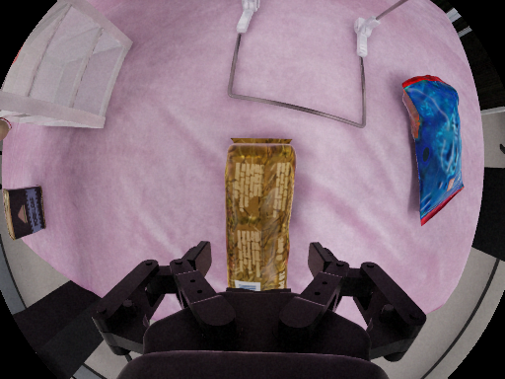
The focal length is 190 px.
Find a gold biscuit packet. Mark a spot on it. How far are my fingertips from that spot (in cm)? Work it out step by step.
Where the fingertips would meet: at (259, 251), depth: about 14.7 cm
Gold biscuit packet: at (252, 174), depth: about 13.2 cm
Forward = object depth - fingertip depth = 13.2 - 14.7 = -1.5 cm
Right of the fingertips: about -0.6 cm
Down from the fingertips: about -6.2 cm
Total distance = sqrt(forward^2 + right^2 + down^2) = sqrt((-1.5)^2 + (-0.6)^2 + (-6.2)^2) = 6.4 cm
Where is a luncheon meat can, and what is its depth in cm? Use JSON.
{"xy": [42, 210], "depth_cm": 20.1}
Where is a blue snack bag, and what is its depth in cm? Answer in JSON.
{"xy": [445, 177], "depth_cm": 12.8}
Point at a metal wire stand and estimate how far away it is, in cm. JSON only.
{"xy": [367, 26], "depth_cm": 13.1}
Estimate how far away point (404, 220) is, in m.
0.180
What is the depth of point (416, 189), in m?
0.175
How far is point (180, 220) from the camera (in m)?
0.190
